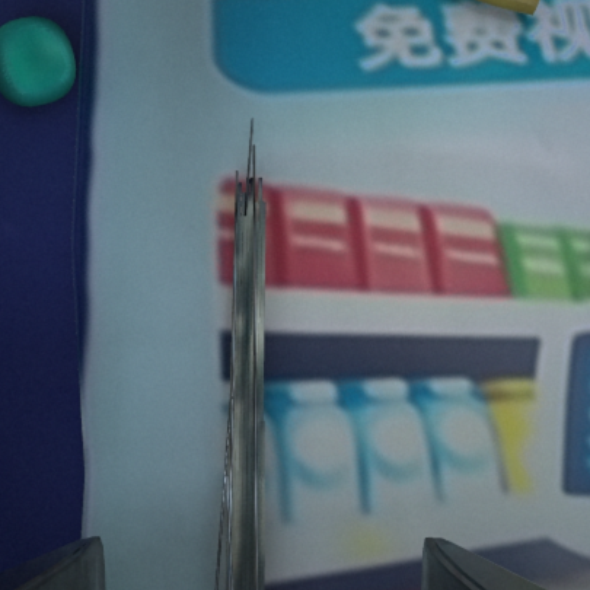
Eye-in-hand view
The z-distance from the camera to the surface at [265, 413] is 15.9 cm.
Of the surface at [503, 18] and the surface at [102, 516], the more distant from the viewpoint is the surface at [503, 18].
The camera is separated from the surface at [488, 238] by 17.3 cm.
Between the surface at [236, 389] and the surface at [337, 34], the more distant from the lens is the surface at [337, 34].
